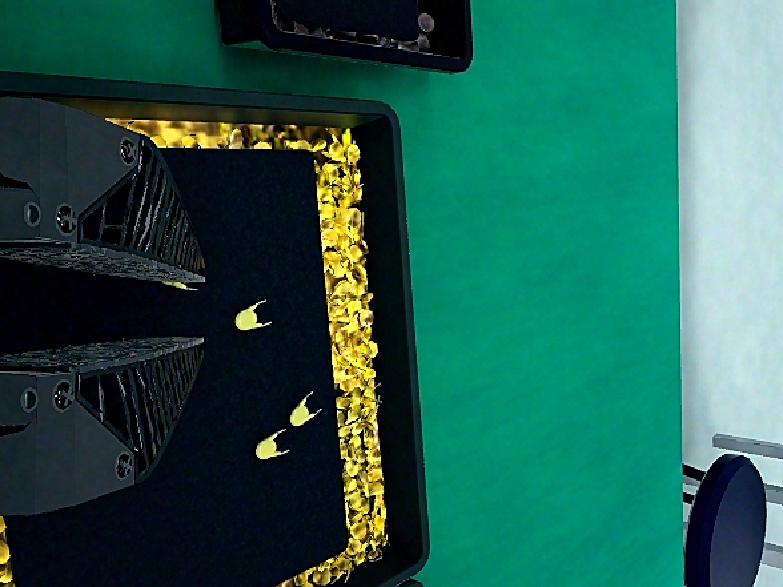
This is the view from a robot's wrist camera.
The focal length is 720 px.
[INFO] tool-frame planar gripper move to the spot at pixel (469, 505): Right: 6.2cm; down: 9.5cm.
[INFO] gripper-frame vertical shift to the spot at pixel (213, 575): Down: 8.4cm.
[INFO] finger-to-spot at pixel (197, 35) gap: 10.0cm.
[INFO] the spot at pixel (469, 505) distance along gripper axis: 16.9cm.
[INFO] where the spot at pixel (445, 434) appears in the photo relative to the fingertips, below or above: Below.
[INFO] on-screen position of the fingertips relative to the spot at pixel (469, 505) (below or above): Above.
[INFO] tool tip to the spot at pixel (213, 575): 9.0cm.
